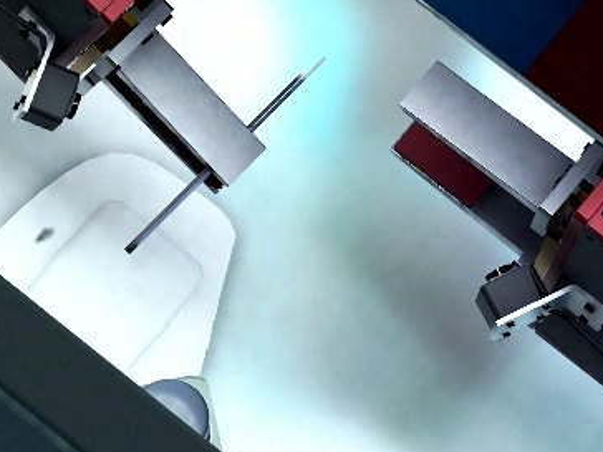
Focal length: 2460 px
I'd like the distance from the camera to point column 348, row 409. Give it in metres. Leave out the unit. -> 1.23
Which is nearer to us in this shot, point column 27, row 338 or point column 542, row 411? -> point column 27, row 338
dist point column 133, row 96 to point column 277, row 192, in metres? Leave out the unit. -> 0.20
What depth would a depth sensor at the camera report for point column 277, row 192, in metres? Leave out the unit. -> 1.26
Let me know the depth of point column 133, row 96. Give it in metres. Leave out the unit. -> 1.08
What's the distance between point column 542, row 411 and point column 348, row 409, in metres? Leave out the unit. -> 0.10
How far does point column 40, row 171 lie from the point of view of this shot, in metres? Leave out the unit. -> 1.26
